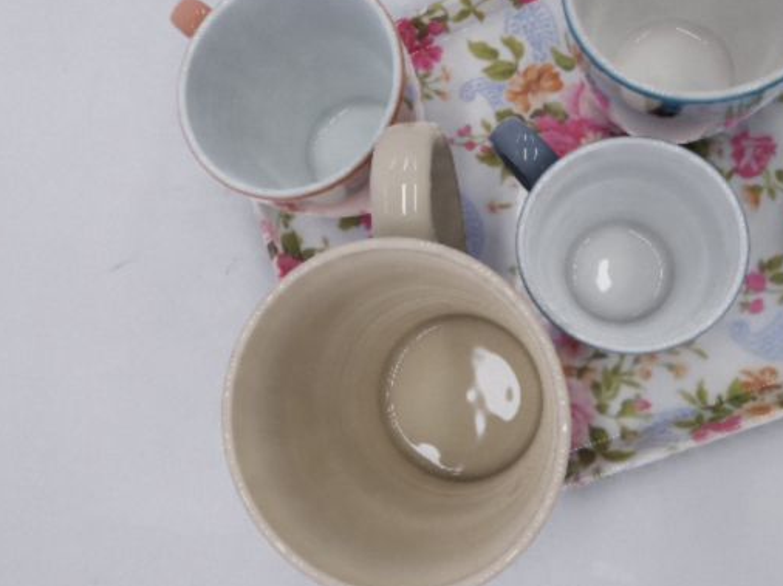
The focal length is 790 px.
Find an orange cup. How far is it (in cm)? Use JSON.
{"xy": [307, 88], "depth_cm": 34.4}
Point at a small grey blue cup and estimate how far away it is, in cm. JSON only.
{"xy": [641, 265], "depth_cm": 32.1}
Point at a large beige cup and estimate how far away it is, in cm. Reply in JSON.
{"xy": [348, 421], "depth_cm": 29.6}
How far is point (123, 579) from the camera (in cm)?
36.4
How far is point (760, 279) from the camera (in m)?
0.32
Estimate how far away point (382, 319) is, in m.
0.30
